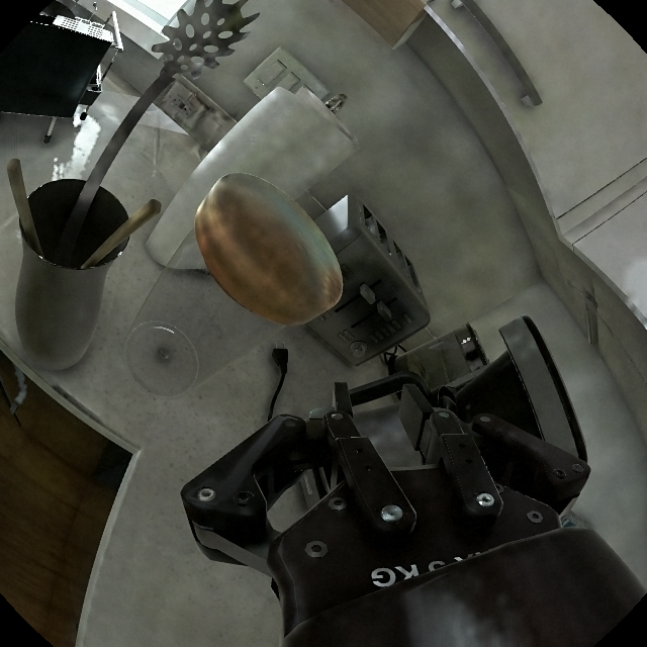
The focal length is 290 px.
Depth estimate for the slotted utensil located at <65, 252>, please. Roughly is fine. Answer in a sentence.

The slotted utensil located at <65, 252> sits 15 cm from the camera.

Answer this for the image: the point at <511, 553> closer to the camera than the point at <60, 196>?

Yes

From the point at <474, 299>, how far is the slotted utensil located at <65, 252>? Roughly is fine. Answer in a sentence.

The vector from the point at <474, 299> to the slotted utensil located at <65, 252> has a length of 95 cm.

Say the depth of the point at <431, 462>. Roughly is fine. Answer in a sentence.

The camera is separated from the point at <431, 462> by 10 cm.

